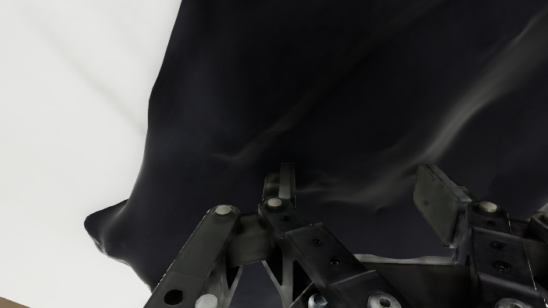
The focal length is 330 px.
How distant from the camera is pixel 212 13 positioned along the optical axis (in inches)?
5.20

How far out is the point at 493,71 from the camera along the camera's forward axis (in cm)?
12.3

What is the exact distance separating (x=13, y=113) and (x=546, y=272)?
0.868 ft

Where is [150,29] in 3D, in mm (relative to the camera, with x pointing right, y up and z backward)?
(-59, 59, -154)

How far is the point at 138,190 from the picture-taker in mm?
202

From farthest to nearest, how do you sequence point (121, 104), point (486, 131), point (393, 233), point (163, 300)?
point (393, 233)
point (121, 104)
point (486, 131)
point (163, 300)

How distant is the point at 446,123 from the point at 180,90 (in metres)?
0.119

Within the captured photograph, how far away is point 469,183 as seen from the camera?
184mm

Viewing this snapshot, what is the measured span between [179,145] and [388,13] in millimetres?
113

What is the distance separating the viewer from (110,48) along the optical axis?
161mm

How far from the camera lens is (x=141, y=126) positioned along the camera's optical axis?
0.193m

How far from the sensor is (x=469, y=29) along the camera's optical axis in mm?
111

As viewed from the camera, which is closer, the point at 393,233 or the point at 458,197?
the point at 458,197

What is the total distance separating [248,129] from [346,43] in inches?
2.09

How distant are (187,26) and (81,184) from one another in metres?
0.153

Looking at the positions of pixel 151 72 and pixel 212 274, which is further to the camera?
pixel 151 72

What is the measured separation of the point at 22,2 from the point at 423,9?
17.1 centimetres

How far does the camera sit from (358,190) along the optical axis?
0.174 m

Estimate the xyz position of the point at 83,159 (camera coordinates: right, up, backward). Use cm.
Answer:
(-12.6, -0.4, -21.4)

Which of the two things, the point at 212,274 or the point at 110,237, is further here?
the point at 110,237

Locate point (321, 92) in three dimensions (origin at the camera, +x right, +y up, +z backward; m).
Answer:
(0.019, 0.025, -0.134)

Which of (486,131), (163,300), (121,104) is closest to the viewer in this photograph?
(163,300)

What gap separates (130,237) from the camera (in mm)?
214
